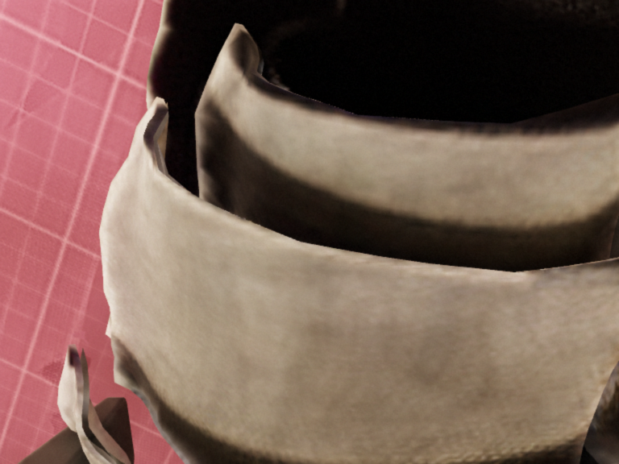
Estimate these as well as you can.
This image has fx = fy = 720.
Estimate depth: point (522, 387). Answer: 0.065 meters.
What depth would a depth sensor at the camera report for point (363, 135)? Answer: 0.058 meters.
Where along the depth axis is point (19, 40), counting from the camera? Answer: 0.168 meters.
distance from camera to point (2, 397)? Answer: 0.221 meters.
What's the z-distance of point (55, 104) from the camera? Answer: 0.174 meters.
